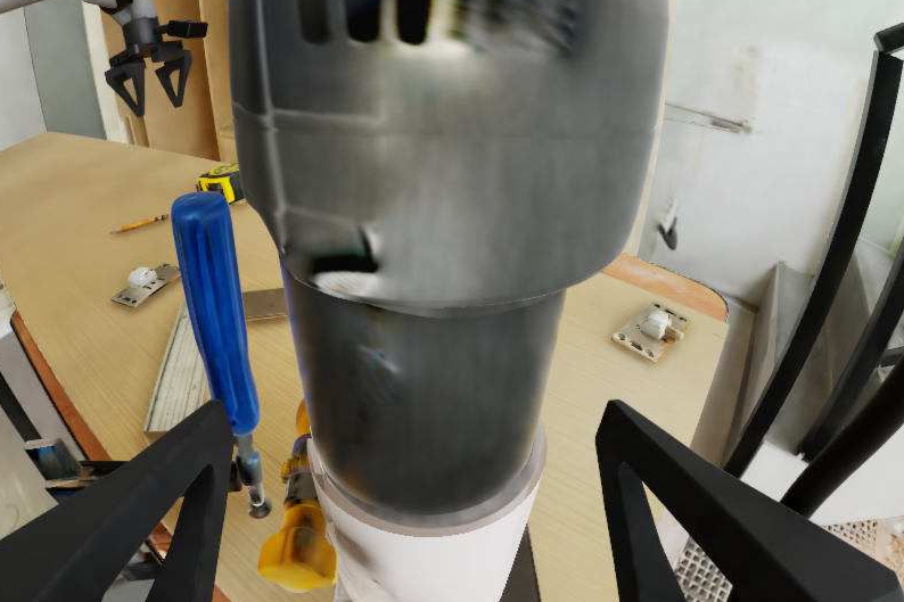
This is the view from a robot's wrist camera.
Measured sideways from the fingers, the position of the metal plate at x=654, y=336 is 19 cm to the right.
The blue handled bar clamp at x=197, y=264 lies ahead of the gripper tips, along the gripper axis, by 6 cm.
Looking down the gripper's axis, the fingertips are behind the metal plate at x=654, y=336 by 20 cm.
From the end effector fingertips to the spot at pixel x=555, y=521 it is 16 cm.
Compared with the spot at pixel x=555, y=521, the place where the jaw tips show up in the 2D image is higher.
